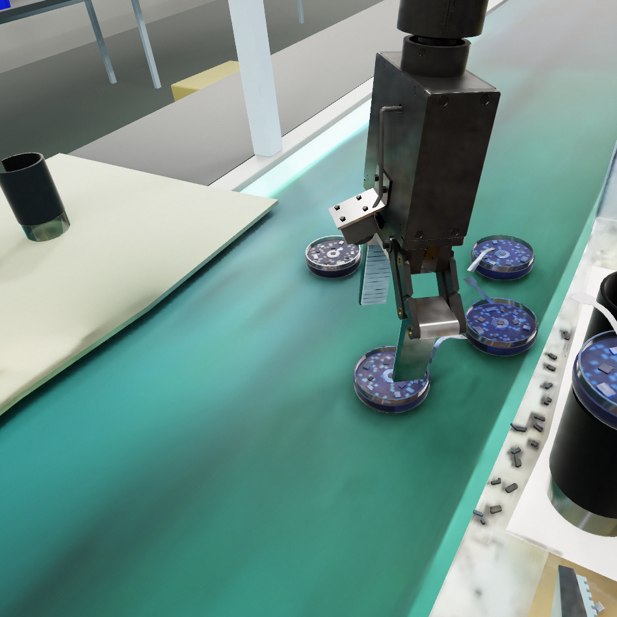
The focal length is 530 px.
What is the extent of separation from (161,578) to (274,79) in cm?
109.0

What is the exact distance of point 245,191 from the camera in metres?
0.802

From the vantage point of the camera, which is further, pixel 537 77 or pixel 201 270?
pixel 537 77

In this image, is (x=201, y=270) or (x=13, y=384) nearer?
(x=13, y=384)

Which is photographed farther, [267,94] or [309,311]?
[267,94]

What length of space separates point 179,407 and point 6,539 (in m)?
0.160

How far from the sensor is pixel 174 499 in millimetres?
409

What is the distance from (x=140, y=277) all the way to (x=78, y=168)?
1.302 ft

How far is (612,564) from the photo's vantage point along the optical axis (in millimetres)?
327

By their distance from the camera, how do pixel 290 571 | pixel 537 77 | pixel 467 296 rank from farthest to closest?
1. pixel 537 77
2. pixel 467 296
3. pixel 290 571

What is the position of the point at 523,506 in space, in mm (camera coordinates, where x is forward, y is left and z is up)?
(360, -143, -132)

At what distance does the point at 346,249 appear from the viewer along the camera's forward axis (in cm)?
62.4

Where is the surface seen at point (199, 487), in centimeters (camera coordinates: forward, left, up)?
(41.5, 8.5, -13.9)

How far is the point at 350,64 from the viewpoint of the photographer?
4.018 feet

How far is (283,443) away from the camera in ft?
1.443

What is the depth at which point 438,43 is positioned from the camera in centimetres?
28.9

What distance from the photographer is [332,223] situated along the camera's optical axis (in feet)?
2.309

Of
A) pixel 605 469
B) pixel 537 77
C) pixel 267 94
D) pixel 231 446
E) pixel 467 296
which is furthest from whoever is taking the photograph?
pixel 537 77

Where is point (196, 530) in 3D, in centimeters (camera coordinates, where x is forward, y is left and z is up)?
(38.8, 8.2, -16.1)

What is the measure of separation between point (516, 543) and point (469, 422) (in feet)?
0.362

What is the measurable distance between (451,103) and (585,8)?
1530 millimetres

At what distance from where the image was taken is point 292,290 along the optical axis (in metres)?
0.598

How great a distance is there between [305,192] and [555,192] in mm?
341
